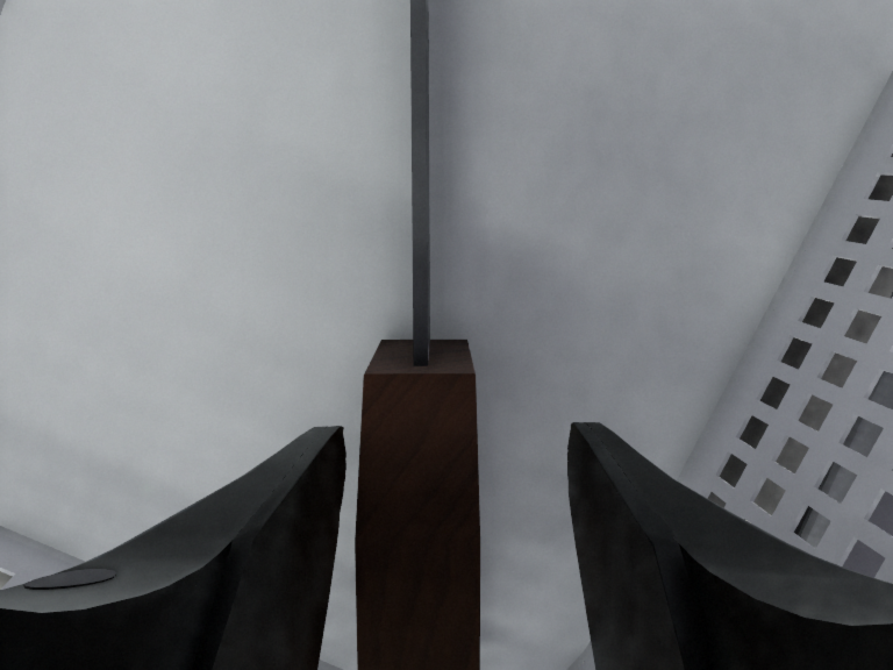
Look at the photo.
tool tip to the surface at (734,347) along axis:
0.040 m.
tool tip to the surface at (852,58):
0.131 m.
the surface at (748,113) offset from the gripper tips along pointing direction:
0.079 m.
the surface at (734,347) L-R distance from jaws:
0.071 m to the right.
